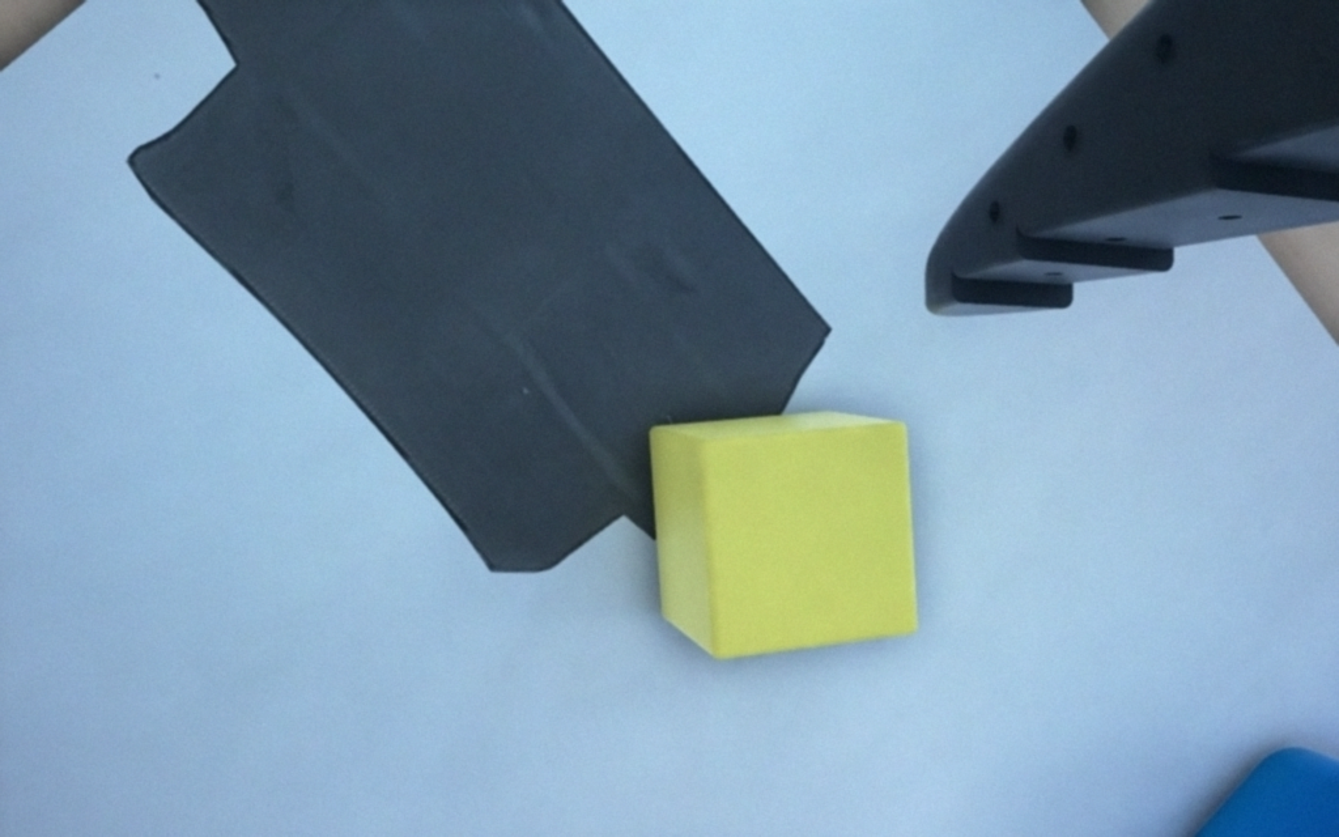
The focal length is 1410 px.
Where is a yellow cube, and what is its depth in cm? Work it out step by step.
Pixel: (816, 542)
Endpoints: (776, 416), (793, 649)
Size in the image = sqrt((793 - 776)^2 + (649 - 416)^2) = 234 px
Real size ≈ 2.9 cm
Distance = focal length * real size / size in the image = 1410 * 2.9 / 234 = 17.5 cm
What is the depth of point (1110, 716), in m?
0.198
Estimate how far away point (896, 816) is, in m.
0.191
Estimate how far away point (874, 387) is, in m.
0.186
